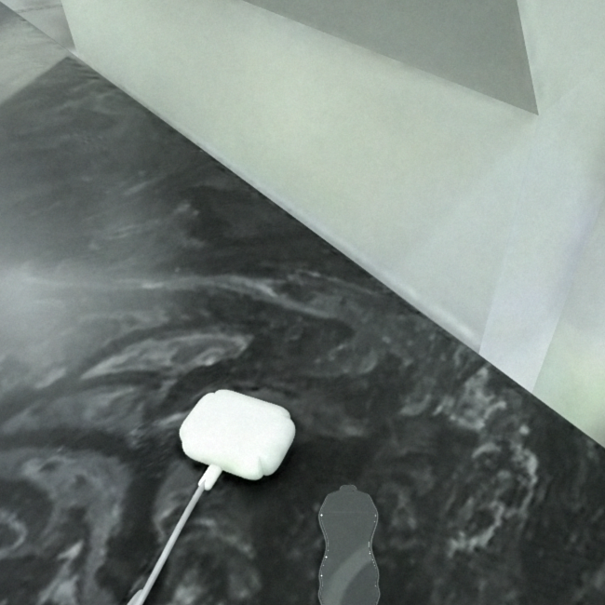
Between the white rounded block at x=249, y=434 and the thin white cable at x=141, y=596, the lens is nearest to the thin white cable.
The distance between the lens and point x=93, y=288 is 42.2 cm.
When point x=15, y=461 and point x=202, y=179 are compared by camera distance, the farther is point x=202, y=179.
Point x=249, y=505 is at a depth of 27.9 cm.
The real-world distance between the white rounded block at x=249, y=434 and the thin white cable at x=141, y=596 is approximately 8.6 cm.
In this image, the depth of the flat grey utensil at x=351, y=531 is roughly 25.2 cm.
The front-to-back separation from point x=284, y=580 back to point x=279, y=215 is 23.7 cm.
